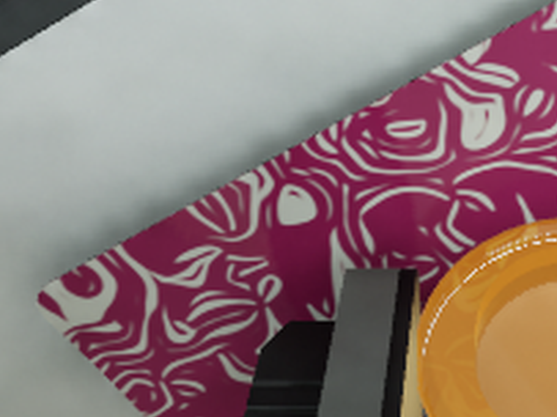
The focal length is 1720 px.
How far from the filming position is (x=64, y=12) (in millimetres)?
158

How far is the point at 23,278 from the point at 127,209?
1.3 centimetres

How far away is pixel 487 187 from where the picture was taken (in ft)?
0.522

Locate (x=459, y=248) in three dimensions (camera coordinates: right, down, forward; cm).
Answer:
(1.7, 0.4, 16.3)

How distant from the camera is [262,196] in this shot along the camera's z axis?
16.0 cm

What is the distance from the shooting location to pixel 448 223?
0.161 meters

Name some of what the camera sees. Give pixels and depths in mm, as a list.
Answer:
- orange disc [525, 338]: 157 mm

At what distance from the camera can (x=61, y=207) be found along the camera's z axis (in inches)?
6.61

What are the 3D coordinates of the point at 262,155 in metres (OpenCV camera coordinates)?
(-0.002, -0.005, 0.163)

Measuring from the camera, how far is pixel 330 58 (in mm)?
158

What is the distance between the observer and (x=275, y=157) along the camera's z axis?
0.515ft

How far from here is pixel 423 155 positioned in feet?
0.515
